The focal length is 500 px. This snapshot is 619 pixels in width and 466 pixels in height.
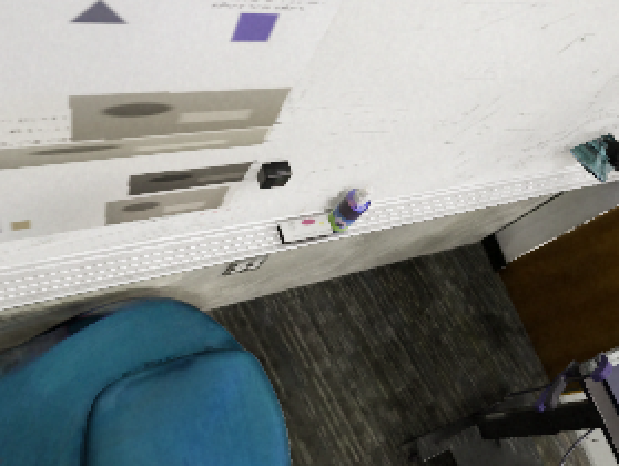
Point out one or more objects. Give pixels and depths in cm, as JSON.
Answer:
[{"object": "teal cloth", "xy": [591, 156], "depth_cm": 134.6}]

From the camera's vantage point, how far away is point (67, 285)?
3.208 feet

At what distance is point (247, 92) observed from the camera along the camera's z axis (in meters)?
0.64

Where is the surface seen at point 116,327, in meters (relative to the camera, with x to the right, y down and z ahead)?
(-0.458, 0.214, 1.274)

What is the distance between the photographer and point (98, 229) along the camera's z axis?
2.974 ft

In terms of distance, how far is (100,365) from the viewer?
130.9 cm

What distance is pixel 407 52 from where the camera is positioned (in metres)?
0.67

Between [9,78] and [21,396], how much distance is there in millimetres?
829

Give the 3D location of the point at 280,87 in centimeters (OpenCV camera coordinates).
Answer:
(-3.8, -19.8, 65.5)

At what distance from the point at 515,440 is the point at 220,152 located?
1.74m

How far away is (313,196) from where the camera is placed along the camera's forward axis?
1088mm

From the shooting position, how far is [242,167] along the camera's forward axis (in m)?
0.84

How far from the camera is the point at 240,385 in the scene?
55.52 inches
